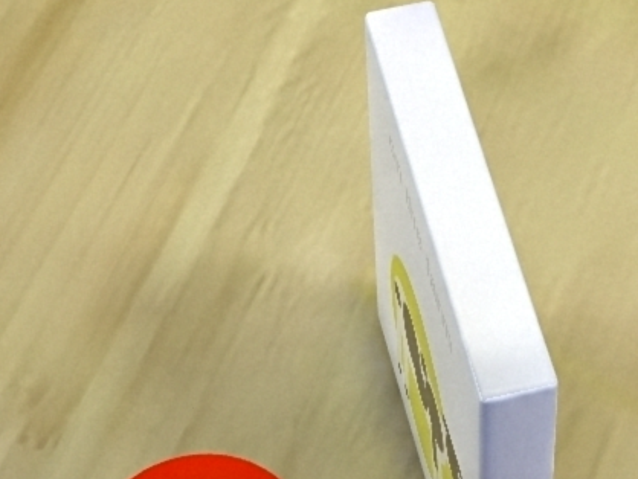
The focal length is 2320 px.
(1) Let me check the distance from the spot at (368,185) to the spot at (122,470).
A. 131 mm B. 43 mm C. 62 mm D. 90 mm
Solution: D. 90 mm
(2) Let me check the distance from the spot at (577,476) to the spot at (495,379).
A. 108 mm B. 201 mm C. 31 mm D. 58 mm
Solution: A. 108 mm
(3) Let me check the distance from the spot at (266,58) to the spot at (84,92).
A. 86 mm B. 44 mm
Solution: B. 44 mm
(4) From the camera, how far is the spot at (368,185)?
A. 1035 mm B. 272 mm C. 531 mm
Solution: C. 531 mm
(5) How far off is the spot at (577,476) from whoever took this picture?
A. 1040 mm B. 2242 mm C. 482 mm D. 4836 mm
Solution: C. 482 mm
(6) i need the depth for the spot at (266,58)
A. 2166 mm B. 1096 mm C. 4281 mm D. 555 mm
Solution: D. 555 mm
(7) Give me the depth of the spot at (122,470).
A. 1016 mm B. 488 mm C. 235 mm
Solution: B. 488 mm
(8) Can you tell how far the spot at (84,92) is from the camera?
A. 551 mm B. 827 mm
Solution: A. 551 mm
